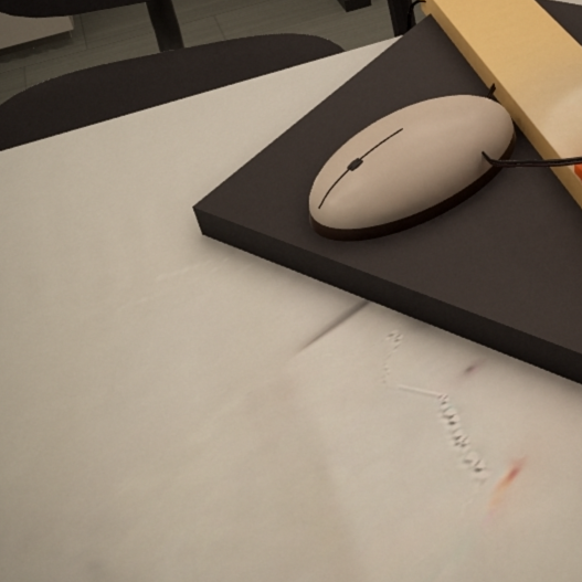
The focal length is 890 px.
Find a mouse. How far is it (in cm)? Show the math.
Pixel: (403, 155)
Opposite edges: (309, 217), (510, 117)
Apparent size = √((510 - 309)² + (217 - 117)²) = 225 px
Real size ≈ 10.8 cm
Distance = focal length · real size / apparent size = 890 · 10.8 / 225 = 42.7 cm
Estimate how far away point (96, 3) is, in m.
1.096
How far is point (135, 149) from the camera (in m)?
0.499
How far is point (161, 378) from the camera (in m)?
0.365
